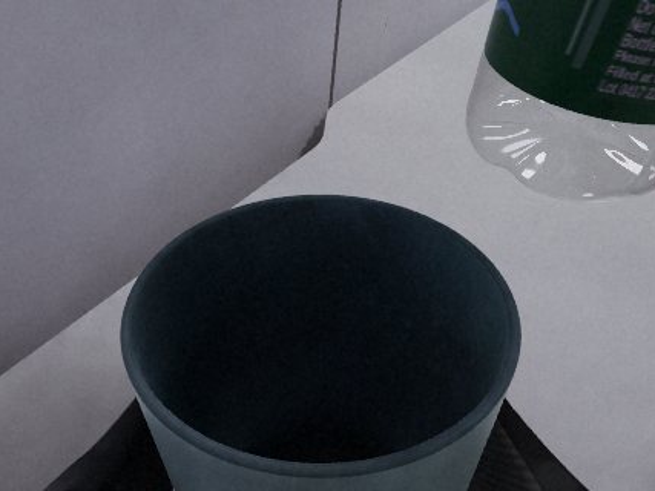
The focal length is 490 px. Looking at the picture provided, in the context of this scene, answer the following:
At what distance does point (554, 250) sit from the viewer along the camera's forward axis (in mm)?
306

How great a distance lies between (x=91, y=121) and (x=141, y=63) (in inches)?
1.48

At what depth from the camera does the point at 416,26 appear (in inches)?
18.55

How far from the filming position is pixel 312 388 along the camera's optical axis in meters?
0.159

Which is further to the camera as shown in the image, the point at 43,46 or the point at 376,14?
the point at 376,14

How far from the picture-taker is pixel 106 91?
22.7cm

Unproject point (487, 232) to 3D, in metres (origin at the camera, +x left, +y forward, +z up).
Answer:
(-0.101, 0.313, 0.008)

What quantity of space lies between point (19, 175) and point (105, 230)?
62mm

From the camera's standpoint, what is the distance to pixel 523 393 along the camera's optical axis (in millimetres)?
236

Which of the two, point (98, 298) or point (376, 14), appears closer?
point (98, 298)

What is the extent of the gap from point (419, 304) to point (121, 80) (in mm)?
187

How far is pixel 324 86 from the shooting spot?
385 millimetres

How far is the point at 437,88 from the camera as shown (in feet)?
1.446

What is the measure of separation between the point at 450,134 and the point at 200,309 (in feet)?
1.045

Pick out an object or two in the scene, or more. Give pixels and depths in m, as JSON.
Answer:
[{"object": "teal cup", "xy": [318, 290], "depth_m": 0.136}]

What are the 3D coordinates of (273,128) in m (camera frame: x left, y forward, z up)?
(0.039, 0.354, 0.085)

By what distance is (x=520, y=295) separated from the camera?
279mm

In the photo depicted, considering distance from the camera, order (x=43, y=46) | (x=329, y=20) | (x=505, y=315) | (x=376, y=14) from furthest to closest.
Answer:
(x=376, y=14) > (x=329, y=20) > (x=43, y=46) > (x=505, y=315)
